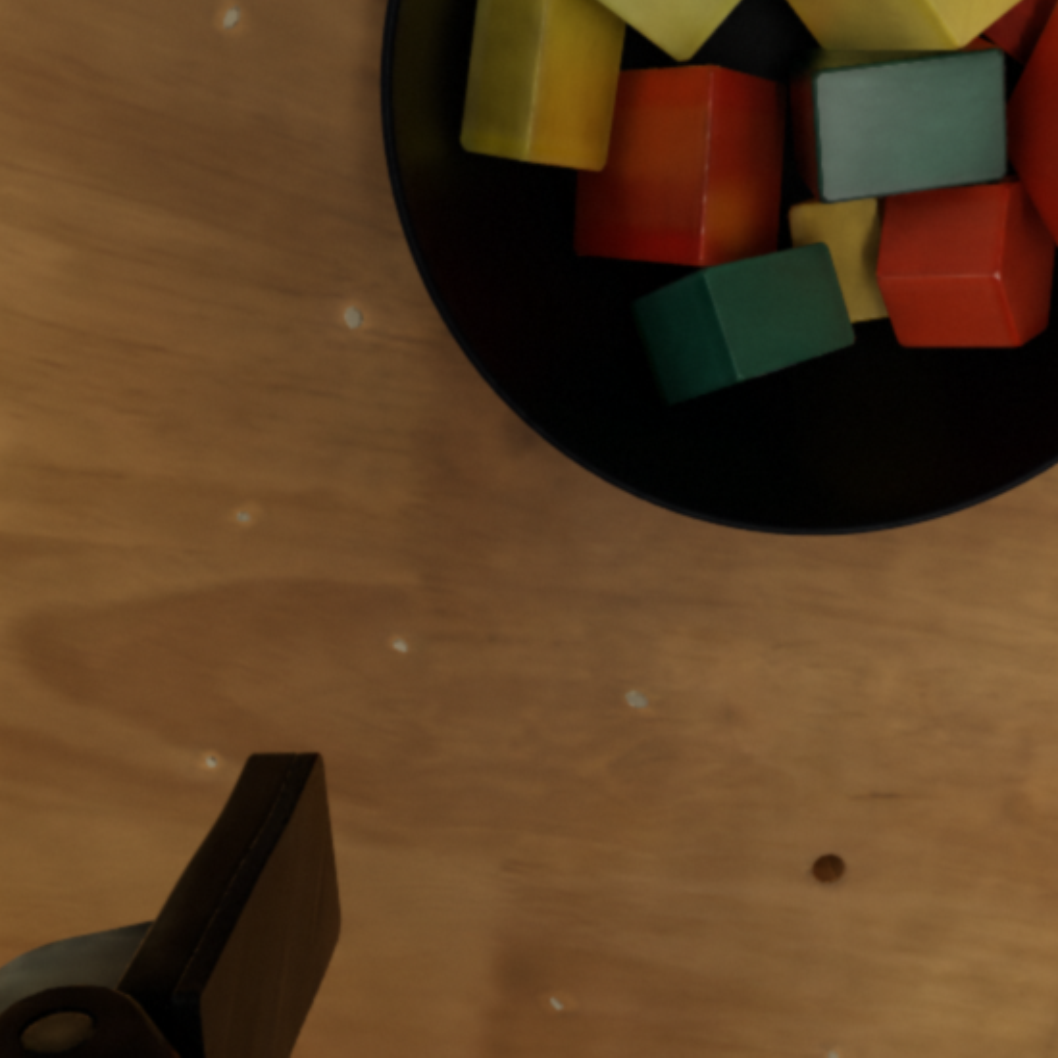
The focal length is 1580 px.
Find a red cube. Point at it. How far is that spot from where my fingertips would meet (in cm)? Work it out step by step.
Where the fingertips would meet: at (754, 770), depth ≈ 16.9 cm
Red cube: at (687, 199), depth ≈ 32.2 cm
Ahead = object depth − fingertip depth = 32.2 − 16.9 = 15.3 cm
Right of the fingertips ≈ -1.1 cm
Down from the fingertips ≈ -9.1 cm
Total distance = √(ahead² + right² + down²) = √(15.3² + (-1.1)² + (-9.1)²) = 17.8 cm
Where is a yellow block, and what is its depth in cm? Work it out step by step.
Position in the image: (551, 112)
Edges: (469, 57), (617, 77)
Apparent size = √((617 − 469)² + (77 − 57)²) = 149 px
Actual size ≈ 3.2 cm
Distance from the camera = focal length × actual size / apparent size = 1580 × 3.2 / 149 = 33.9 cm
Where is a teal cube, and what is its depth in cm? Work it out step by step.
Position in the image: (839, 135)
Edges: (792, 127), (1005, 114)
Apparent size = √((1005 − 792)² + (127 − 114)²) = 213 px
Actual size ≈ 4.8 cm
Distance from the camera = focal length × actual size / apparent size = 1580 × 4.8 / 213 = 35.6 cm
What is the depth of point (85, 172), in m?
0.35
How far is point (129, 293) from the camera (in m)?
0.36
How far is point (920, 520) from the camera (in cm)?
33.0
